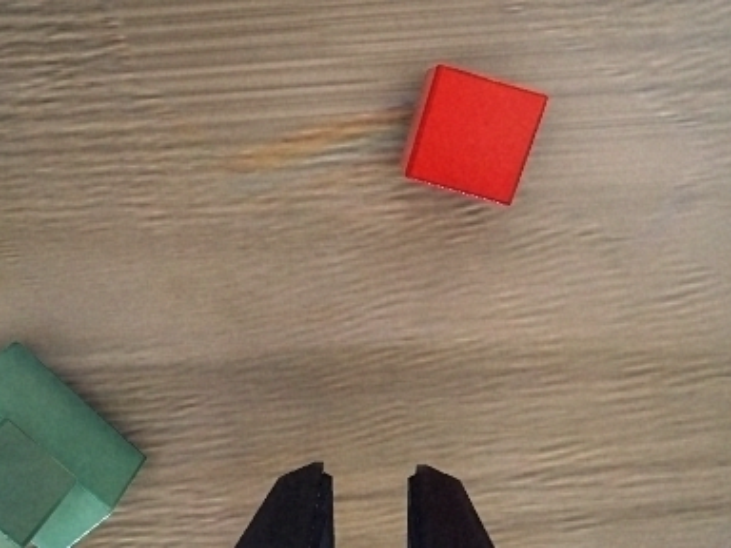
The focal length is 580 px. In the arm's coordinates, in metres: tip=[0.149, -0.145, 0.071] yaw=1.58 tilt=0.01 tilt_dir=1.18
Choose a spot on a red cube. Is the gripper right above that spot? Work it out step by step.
Red cube: pixel (492, 153)
Going straight down, the gripper lands at: (375, 373)
Offset right in the image ≈ 0.030 m
Offset up in the image ≈ 0.077 m
Image right, in the arm's axes = (cos(yaw), sin(yaw)) = (cos(1.58), sin(1.58)) = (-0.009, 1.000)
Image up, in the arm's axes = (-sin(yaw), cos(yaw)) = (-1.000, -0.009)
Move = offset right · image right + offset up · image up = 0.030 · (-0.009, 1.000) + 0.077 · (-1.000, -0.009) = (-0.077, 0.029) m
Goal = tip + move = (0.149, -0.145) + (-0.077, 0.029) = (0.072, -0.116) m
Distance to move = √((-0.077)² + 0.029²) = 0.082 m
Lined up (within 0.02 m)? 0.082 ≥ 0.02, so no
